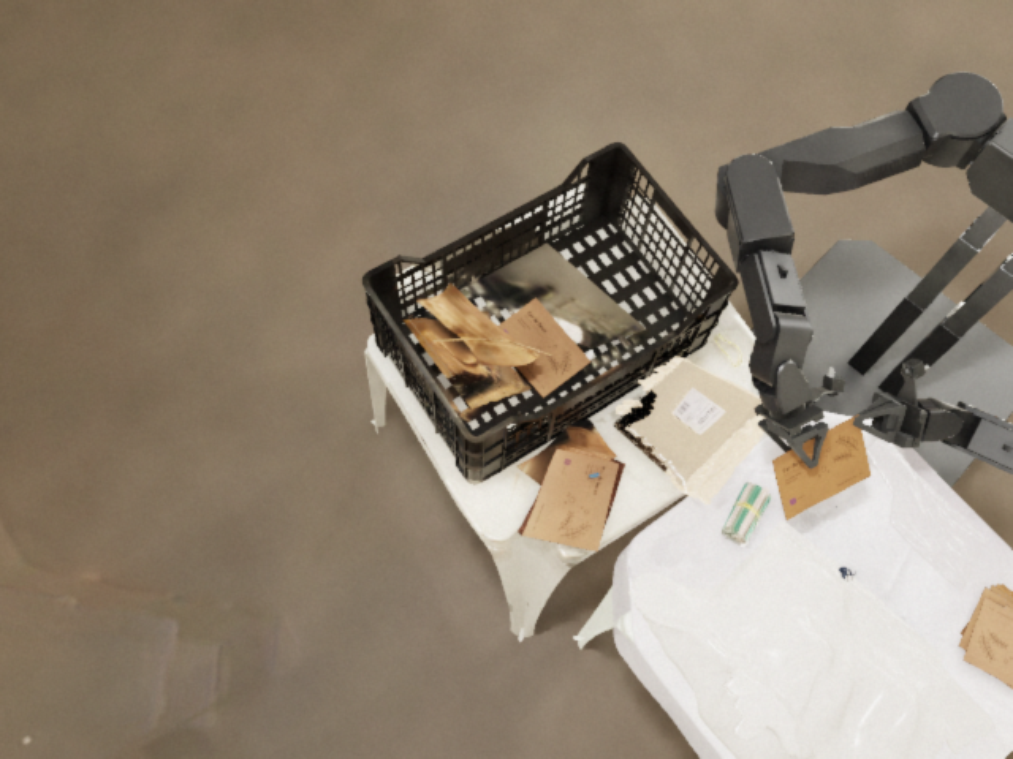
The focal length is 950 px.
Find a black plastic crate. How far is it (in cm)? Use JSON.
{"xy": [500, 269], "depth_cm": 196.4}
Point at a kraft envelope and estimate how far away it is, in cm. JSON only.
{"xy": [798, 494], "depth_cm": 158.7}
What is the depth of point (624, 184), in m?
1.881
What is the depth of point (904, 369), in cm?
157.7
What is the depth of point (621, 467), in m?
1.798
